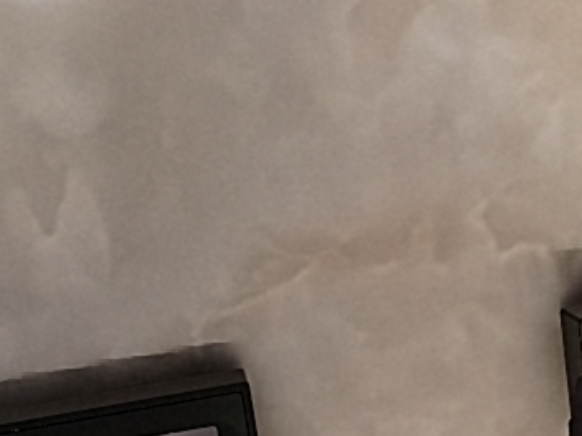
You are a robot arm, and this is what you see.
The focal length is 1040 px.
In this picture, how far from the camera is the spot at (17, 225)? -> Looks like 20.9 centimetres.
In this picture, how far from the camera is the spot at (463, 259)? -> Looks like 22.2 centimetres.
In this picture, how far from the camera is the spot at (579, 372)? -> Looks like 22.0 centimetres.
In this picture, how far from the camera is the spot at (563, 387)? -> Looks like 22.9 centimetres.
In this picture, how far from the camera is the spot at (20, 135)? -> Looks like 20.6 centimetres.
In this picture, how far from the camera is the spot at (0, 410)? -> Looks like 21.2 centimetres.
